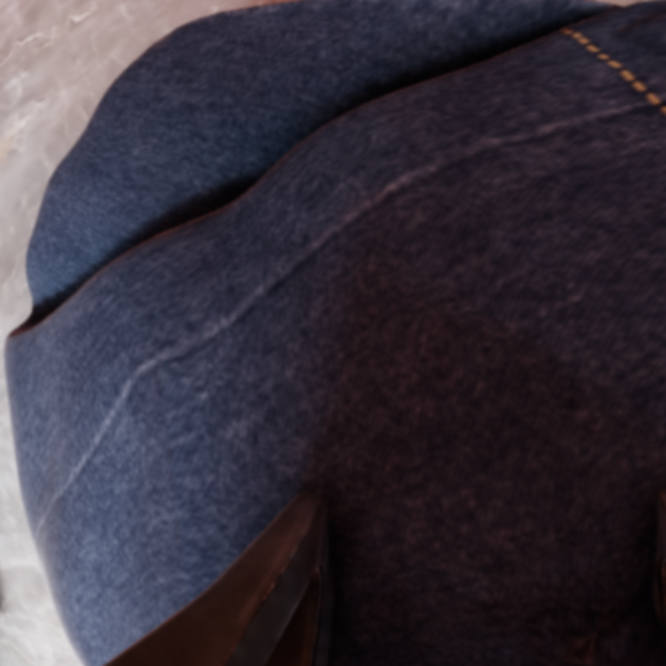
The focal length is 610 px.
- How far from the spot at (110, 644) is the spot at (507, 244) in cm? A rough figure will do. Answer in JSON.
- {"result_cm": 14}
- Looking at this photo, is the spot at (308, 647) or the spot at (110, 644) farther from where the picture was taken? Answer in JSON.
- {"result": "spot at (110, 644)"}
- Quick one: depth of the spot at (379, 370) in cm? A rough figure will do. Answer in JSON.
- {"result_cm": 10}
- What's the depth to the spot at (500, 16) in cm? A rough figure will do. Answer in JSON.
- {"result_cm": 10}
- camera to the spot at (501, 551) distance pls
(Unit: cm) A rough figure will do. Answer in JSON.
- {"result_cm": 10}
